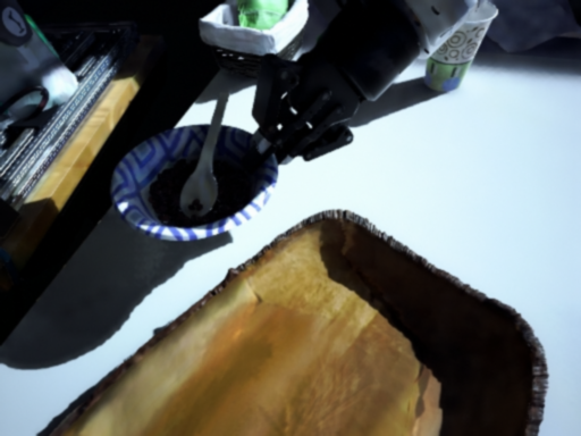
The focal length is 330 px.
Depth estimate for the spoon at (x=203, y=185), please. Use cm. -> 33.6 centimeters.
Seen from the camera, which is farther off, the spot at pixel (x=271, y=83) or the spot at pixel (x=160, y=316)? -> The spot at pixel (x=160, y=316).
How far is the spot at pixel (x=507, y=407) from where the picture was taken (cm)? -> 24.5 centimeters.
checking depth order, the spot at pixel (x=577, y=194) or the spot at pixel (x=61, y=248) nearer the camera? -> The spot at pixel (x=577, y=194).
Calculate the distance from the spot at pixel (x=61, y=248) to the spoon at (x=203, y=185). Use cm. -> 30.9 centimeters.
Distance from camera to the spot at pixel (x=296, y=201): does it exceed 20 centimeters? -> Yep.
